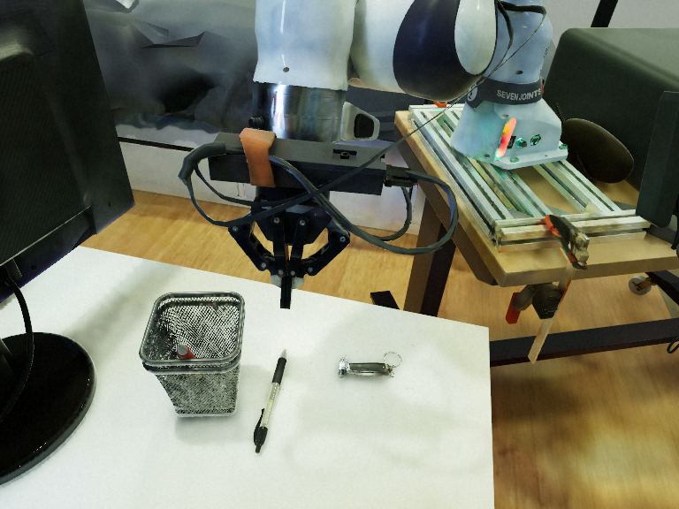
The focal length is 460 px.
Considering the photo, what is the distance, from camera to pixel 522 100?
0.791 m

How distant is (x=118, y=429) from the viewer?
20.58 inches

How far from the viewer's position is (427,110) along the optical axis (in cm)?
108.0

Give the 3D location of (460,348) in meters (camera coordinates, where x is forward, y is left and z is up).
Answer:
(0.640, -0.167, -0.131)

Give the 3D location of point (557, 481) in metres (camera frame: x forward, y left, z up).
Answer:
(1.246, -0.589, -0.613)

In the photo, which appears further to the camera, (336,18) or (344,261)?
(344,261)

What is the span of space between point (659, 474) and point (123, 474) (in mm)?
1417

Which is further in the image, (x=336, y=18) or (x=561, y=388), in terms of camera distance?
(x=561, y=388)

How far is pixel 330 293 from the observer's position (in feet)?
5.747

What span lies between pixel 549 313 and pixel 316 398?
1.349ft

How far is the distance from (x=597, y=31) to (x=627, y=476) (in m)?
1.155

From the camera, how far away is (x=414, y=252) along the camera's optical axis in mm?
356

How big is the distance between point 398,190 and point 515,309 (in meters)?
1.176

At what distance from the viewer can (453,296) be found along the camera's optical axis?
5.831 ft

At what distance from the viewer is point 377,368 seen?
587mm

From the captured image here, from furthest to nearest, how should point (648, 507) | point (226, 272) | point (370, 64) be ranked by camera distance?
point (226, 272)
point (648, 507)
point (370, 64)

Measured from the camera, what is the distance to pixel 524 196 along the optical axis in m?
0.804
